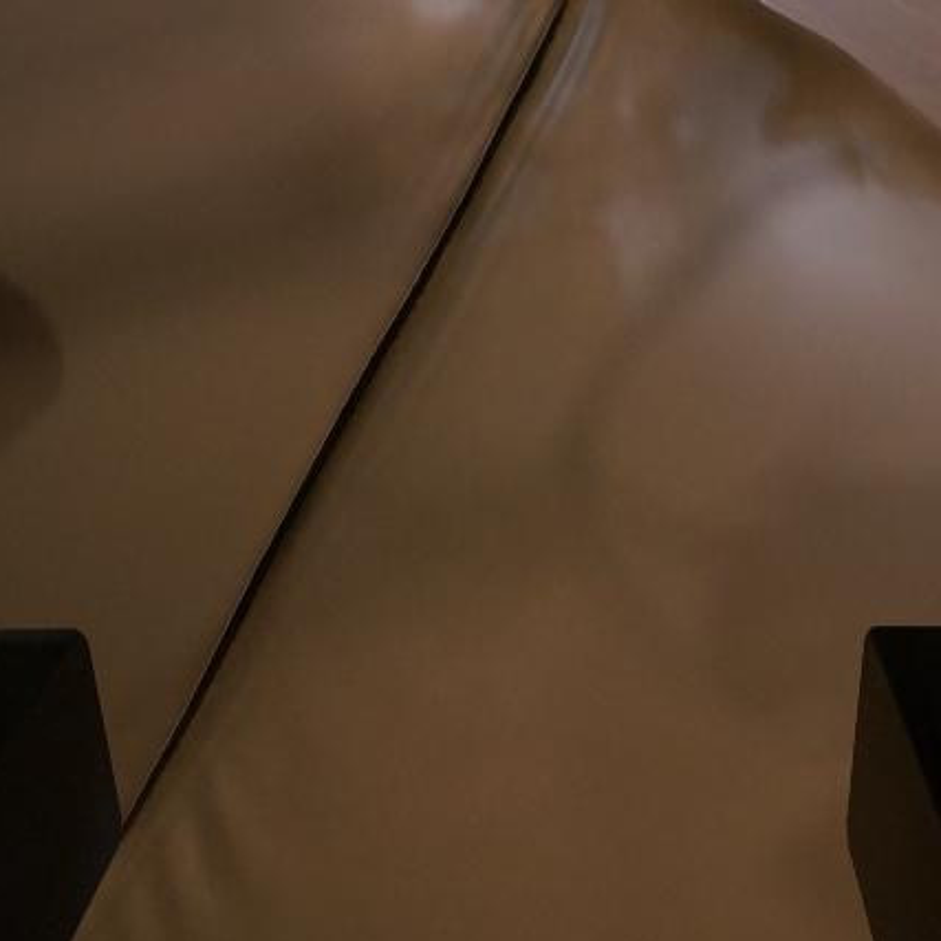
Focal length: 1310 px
Is the spot at (170, 117) located at the right of the gripper, in this picture? Return a boolean. Answer: False
What forward advance puts the fingertips level with the spot at (717, 120)? Give it in inches. Roughly is fine. Digits only. Answer: 13
Estimate how much forward motion is left before the fingertips draw even with the spot at (170, 117). Give it in inches. Roughly is fine. Digits only. Answer: 11
Tell me the sideways offset of the spot at (717, 120) relative to the end effector. Give it in inches. Roughly is fine. Answer: right 2
Am I supposed to move up or down in my camera frame to point at the spot at (170, 117)? Answer: up
